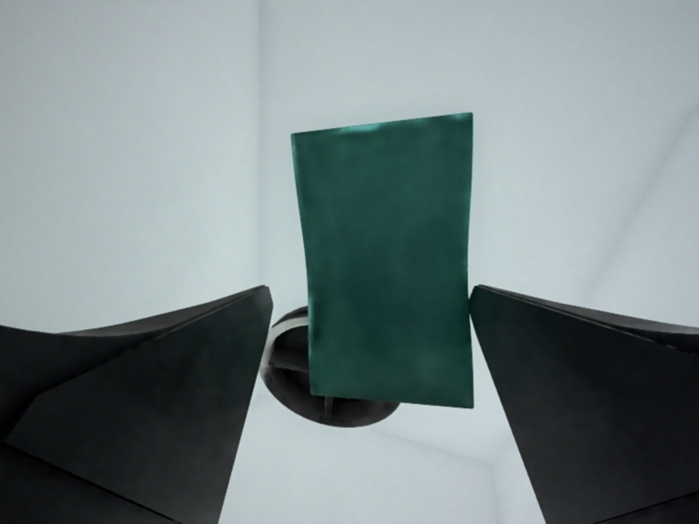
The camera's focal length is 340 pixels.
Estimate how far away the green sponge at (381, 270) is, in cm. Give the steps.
True size ≈ 11.0 cm
Opposite edges: (381, 122), (382, 401)
Size in pixels = √((382 − 381)² + (401 − 122)²) = 279 px
Depth = focal length × true size ÷ size in pixels = 340 × 11.0 ÷ 279 = 13.4 cm
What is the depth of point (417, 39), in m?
0.129
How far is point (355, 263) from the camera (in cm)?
13.7
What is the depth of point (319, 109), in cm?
14.8
